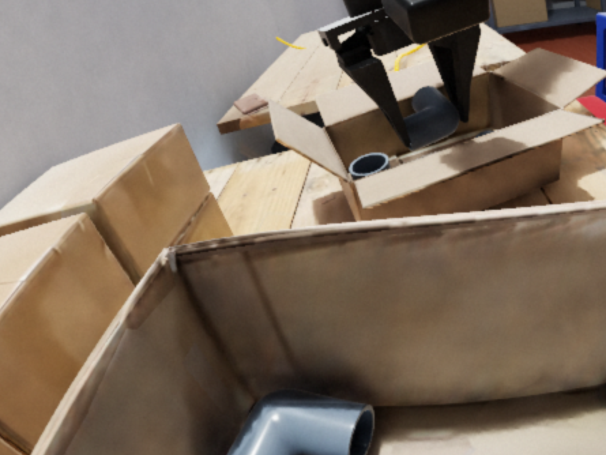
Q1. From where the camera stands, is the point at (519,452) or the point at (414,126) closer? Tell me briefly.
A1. The closer one is the point at (519,452).

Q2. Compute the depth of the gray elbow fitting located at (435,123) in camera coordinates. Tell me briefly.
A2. Approximately 27.6 centimeters.

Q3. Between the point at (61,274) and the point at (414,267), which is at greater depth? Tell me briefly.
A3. The point at (61,274) sits farther back.

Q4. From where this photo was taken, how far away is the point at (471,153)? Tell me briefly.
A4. About 20.9 centimeters.

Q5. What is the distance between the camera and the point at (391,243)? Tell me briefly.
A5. It's about 10.4 centimeters away.

